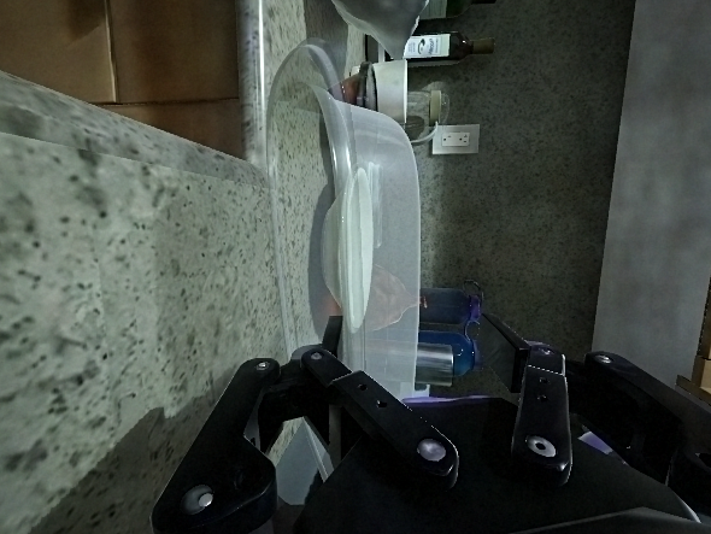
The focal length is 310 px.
1. What's the z-distance of the glass container at [427, 107] from the camera?
(A) 685 mm
(B) 400 mm
(A)
2. How far from the dark blue water bottle at [446, 300] is the glass container at [427, 107]?
(A) 261 mm
(B) 450 mm
(B)
3. checking depth order, the dark blue water bottle at [446, 300] or the spot at [215, 211] nearer the camera?
(A) the dark blue water bottle at [446, 300]
(B) the spot at [215, 211]
(B)
4. Which has the lower depth value, the spot at [679, 303] or the spot at [144, 18]?
(A) the spot at [679, 303]
(B) the spot at [144, 18]
(B)
5. Check whether the distance from the camera to the spot at [499, 498] exceeds 100 mm.
(A) No
(B) Yes
(A)
